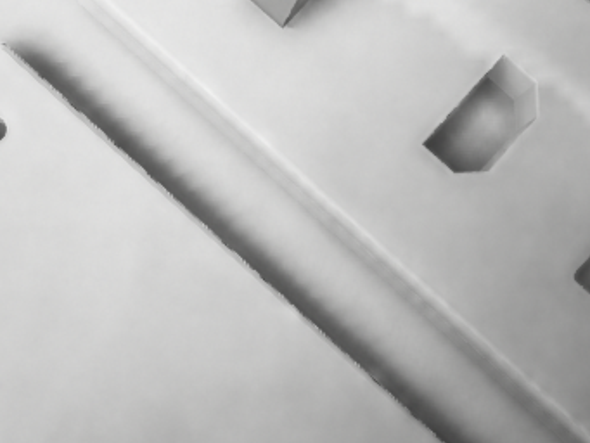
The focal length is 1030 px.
Query: Tell me how far into the scene the spot at column 374, row 2 sits, measured from the camera. [inches]
Result: about 6.4 inches
Query: Checking: how far is the spot at column 296, row 77 from my camera right now, in inches?
Result: about 6.3 inches
Query: Is the separation between the spot at column 587, row 435 and the camera under 9 inches?
Result: yes
